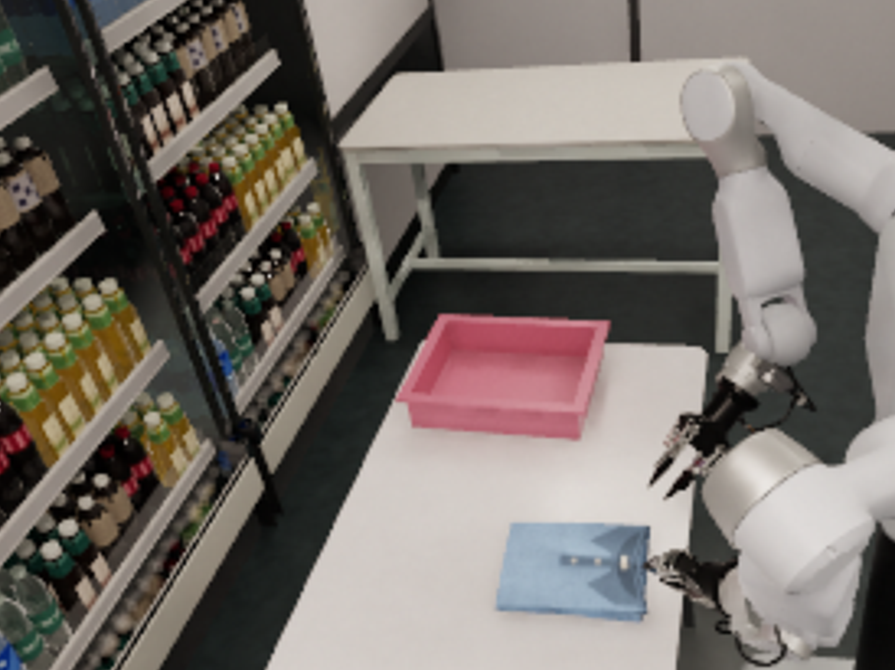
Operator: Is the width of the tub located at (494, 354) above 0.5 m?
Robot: no
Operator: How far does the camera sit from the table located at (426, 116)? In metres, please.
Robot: 3.08 m
